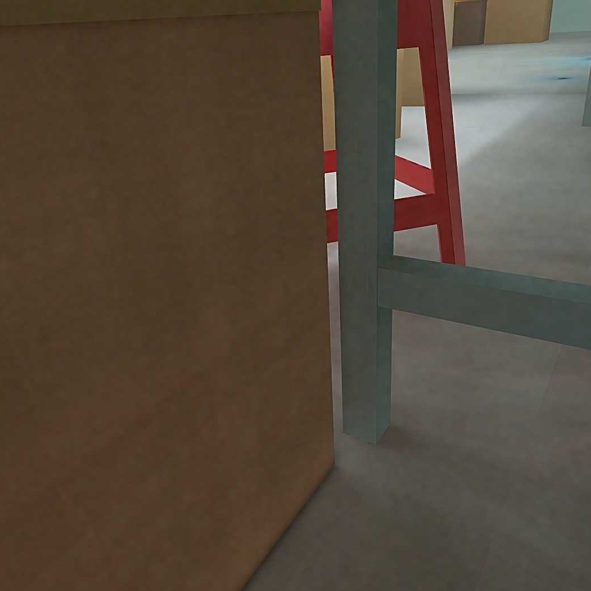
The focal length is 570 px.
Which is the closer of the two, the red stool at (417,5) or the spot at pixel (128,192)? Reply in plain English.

The spot at pixel (128,192), I think.

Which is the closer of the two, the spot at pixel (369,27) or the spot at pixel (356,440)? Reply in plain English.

The spot at pixel (369,27), I think.

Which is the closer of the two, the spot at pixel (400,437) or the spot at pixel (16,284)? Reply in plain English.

The spot at pixel (16,284), I think.

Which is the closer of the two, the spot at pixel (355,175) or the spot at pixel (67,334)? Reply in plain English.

The spot at pixel (67,334), I think.

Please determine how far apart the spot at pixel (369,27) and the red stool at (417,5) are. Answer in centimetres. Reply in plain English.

It's about 32.9cm.

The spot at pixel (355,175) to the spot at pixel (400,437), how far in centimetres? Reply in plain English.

I'd say 29.8cm.

